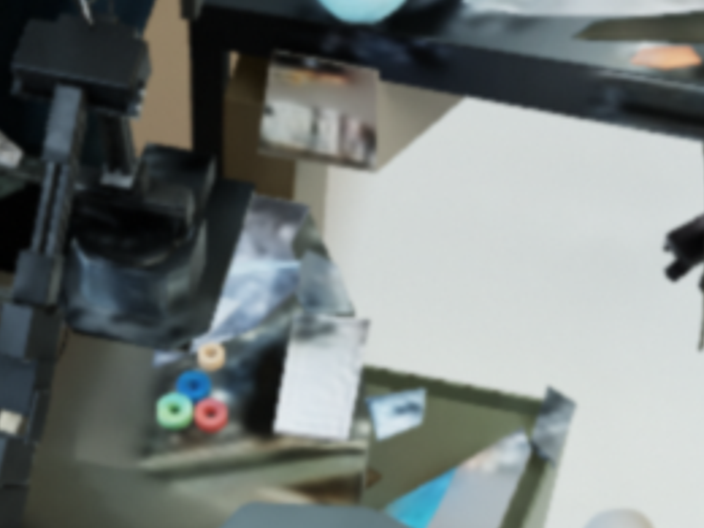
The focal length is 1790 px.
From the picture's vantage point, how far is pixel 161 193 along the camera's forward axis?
157.8cm

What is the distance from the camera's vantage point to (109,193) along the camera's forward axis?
5.176 feet

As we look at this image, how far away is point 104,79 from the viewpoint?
1.340m

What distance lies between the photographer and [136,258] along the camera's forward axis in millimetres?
1593

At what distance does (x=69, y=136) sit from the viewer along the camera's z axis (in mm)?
1348

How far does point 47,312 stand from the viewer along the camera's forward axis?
4.444 ft

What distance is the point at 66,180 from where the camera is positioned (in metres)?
1.352

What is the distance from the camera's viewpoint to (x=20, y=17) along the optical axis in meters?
1.689
